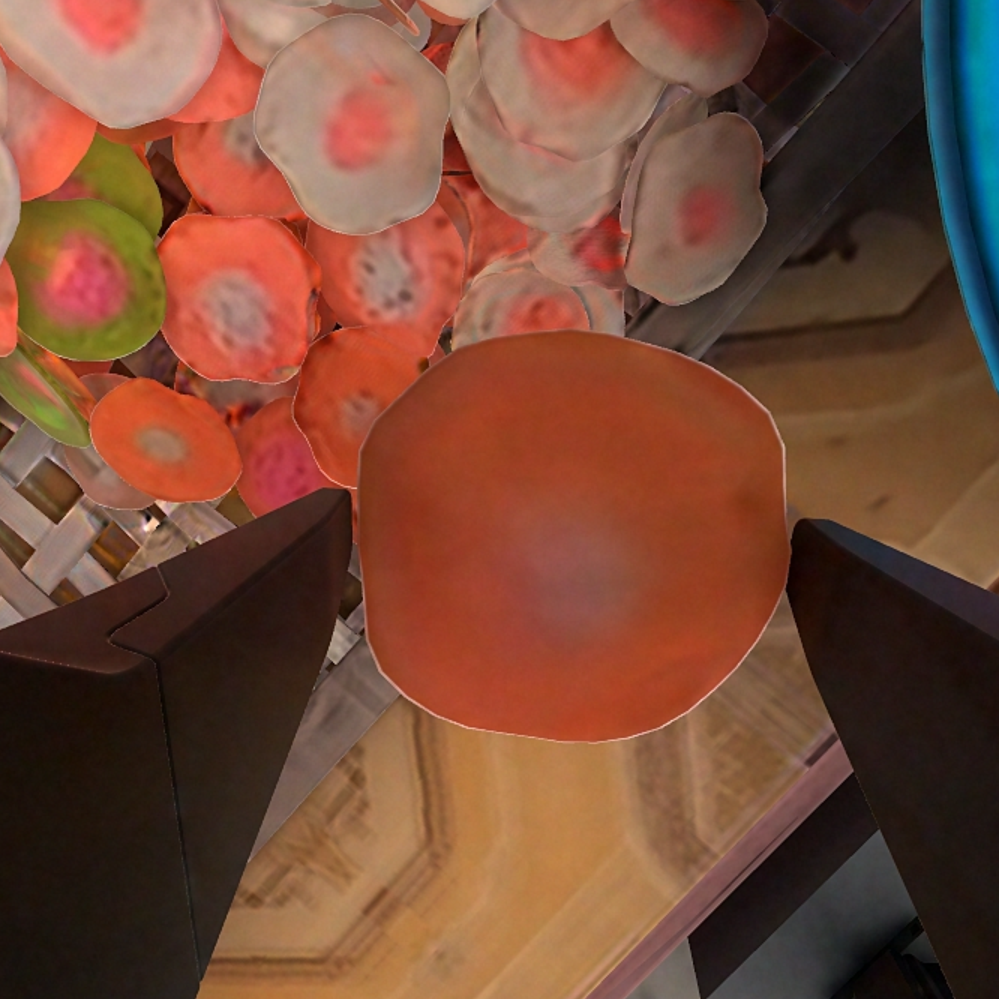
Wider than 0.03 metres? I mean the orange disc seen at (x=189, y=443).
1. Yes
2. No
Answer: 1. Yes
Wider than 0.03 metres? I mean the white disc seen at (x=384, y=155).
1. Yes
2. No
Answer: 1. Yes
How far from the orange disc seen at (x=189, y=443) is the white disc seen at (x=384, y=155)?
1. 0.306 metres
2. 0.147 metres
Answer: 2. 0.147 metres
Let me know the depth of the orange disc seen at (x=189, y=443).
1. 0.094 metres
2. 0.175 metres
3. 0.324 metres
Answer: 3. 0.324 metres
